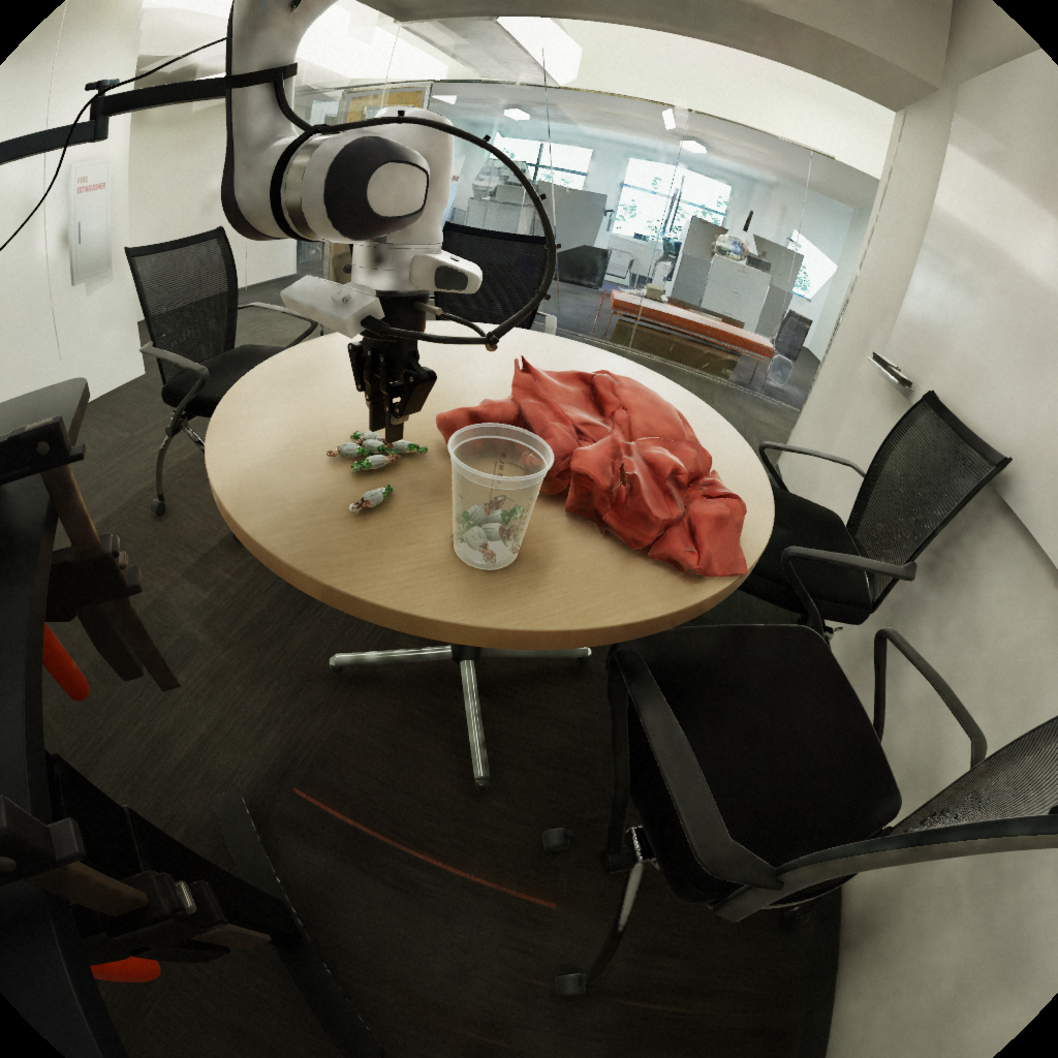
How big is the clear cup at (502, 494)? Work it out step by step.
True span: about 13.4 cm
Edge pixels: (498, 423), (507, 565)
Span in the image = sqrt((507 - 498)^2 + (565 - 423)^2) = 142 px
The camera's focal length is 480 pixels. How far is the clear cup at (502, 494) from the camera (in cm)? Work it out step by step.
Depth = focal length * true span / span in the image = 480 * 13.4 / 142 = 45.3 cm
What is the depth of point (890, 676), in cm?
93.3
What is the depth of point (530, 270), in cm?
168.2
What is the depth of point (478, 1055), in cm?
49.3
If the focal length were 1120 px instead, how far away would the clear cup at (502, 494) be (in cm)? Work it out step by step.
Depth = focal length * true span / span in the image = 1120 * 13.4 / 142 = 105.7 cm
